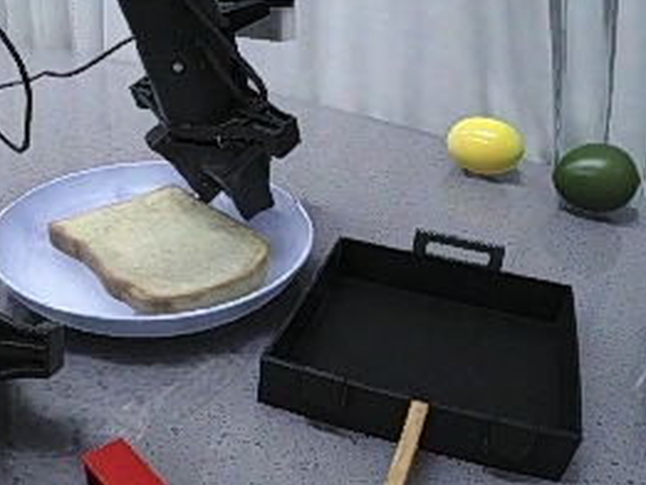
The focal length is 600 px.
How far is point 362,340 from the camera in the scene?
0.35 metres

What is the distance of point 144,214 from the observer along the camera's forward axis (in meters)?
0.41

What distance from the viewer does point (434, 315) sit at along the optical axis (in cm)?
37.5

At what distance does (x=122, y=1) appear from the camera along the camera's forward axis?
1.000ft

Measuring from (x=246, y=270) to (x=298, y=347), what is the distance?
0.190 feet

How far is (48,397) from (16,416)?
2.1cm

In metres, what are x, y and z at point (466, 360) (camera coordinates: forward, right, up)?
(0.338, 0.084, -0.067)

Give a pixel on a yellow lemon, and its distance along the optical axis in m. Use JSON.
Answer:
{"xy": [493, 147], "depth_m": 0.567}

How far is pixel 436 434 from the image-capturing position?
271mm

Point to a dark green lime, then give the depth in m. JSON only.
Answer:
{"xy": [607, 176], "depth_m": 0.500}

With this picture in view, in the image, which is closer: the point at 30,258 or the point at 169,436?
the point at 169,436

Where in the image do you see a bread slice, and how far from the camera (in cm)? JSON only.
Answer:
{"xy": [139, 236], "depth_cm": 38.5}

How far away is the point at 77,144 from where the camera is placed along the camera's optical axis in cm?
59.6

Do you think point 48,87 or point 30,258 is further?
point 48,87

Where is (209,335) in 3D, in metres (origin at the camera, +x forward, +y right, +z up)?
(0.342, -0.065, -0.054)

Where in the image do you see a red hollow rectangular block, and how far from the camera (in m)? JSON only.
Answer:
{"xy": [112, 478], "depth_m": 0.214}

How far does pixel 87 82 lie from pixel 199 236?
1.867 ft

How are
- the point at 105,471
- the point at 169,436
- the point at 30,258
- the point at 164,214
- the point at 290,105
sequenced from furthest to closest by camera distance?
the point at 290,105 > the point at 164,214 > the point at 30,258 > the point at 169,436 > the point at 105,471

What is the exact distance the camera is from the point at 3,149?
1.868 ft

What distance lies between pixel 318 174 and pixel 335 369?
0.28m

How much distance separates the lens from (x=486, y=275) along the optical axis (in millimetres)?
376
